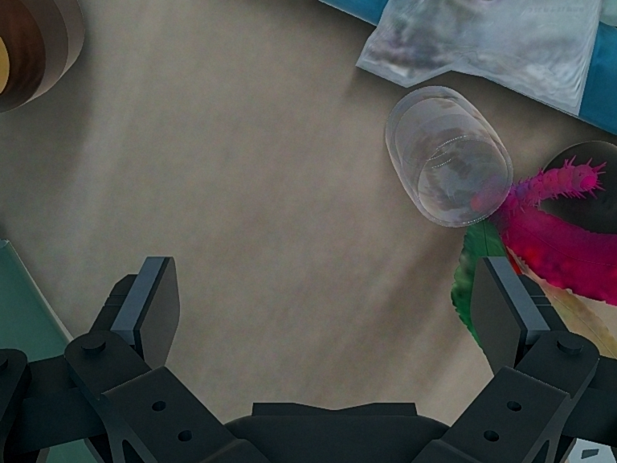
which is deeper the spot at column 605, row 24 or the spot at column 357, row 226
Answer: The spot at column 357, row 226 is farther.
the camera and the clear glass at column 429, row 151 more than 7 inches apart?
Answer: yes
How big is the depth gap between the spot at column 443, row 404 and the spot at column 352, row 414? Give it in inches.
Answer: It's 13.6 inches deeper.
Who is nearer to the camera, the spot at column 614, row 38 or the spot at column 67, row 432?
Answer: It looks like the spot at column 67, row 432 is nearer.
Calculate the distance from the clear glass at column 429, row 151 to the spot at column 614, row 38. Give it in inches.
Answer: Roughly 4.3 inches.
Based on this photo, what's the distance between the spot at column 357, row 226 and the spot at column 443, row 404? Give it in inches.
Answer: roughly 7.0 inches
